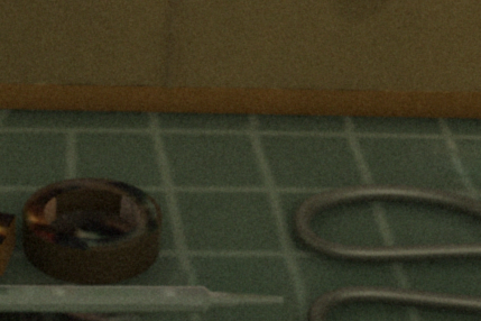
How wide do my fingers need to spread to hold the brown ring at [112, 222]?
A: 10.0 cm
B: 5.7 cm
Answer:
B
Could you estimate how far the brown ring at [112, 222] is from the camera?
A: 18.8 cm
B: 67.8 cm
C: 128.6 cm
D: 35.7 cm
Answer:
B
